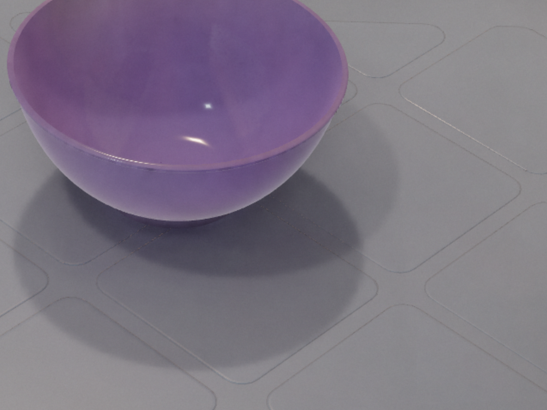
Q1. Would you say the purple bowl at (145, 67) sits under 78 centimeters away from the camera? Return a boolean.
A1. false

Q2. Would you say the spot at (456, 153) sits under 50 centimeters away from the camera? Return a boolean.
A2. false

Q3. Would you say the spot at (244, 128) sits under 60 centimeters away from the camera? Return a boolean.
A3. false

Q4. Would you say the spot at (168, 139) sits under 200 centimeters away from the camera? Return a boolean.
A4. true

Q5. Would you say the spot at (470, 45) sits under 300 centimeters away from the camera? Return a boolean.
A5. true

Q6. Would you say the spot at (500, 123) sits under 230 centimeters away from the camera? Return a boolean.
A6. true

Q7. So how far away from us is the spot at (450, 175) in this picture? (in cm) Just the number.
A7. 105.2

